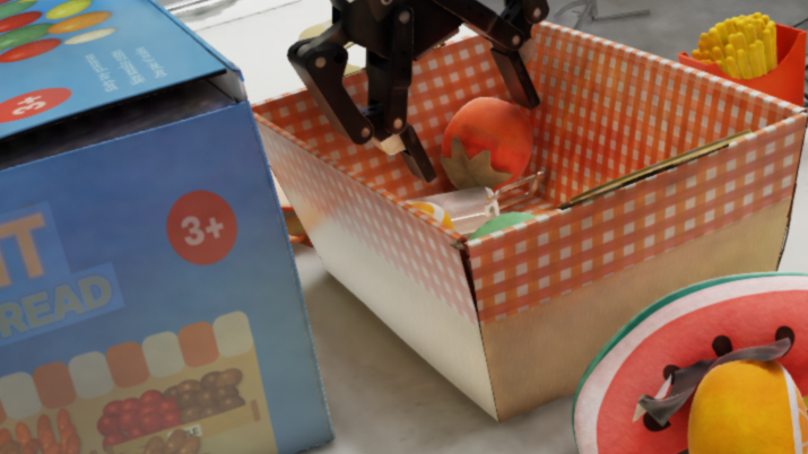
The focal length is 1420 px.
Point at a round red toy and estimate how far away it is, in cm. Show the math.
Location: (501, 132)
Edge pixels: (441, 140), (532, 149)
Apparent size = √((532 - 441)² + (149 - 140)²) = 91 px
Physical size ≈ 5.2 cm
Distance from the camera = focal length · physical size / apparent size = 1420 · 5.2 / 91 = 81.1 cm
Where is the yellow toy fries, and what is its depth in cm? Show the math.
Location: (749, 53)
Edge pixels: (698, 47), (776, 44)
Apparent size = √((776 - 698)² + (47 - 44)²) = 78 px
Physical size ≈ 4.7 cm
Distance from the camera = focal length · physical size / apparent size = 1420 · 4.7 / 78 = 85.6 cm
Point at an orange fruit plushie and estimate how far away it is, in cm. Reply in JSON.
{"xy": [748, 399], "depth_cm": 51.0}
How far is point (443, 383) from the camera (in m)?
0.664
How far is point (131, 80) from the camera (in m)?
0.568
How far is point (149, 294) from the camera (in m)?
0.575
